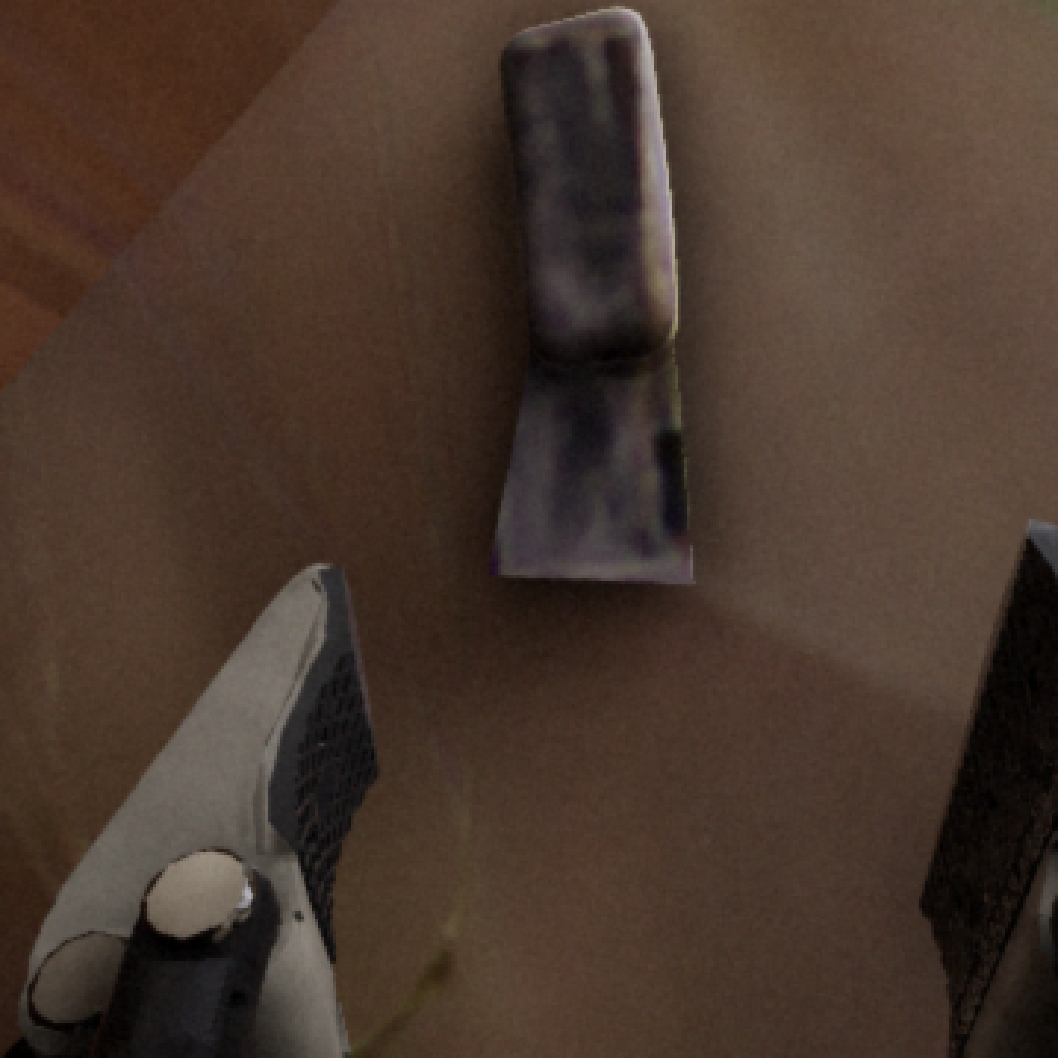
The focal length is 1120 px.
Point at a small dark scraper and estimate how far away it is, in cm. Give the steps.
Pixel: (573, 193)
Opposite edges: (590, 12), (590, 579)
Size in pixels = 579 - 12 = 567 px
Real size ≈ 9.4 cm
Depth = focal length × real size / size in pixels = 1120 × 9.4 / 567 = 18.6 cm
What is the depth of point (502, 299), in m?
0.19
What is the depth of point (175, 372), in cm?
19.7
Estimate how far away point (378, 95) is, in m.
0.20
